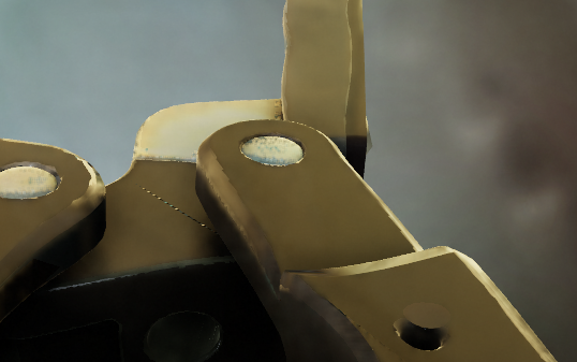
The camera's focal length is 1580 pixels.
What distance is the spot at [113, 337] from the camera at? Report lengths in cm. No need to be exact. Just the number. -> 12
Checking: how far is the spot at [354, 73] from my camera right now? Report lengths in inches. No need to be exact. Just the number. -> 5
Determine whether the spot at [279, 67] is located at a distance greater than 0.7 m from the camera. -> No.
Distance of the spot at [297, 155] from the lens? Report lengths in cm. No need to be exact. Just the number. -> 12
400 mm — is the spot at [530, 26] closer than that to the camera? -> Yes.
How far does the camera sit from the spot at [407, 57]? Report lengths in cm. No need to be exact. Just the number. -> 28
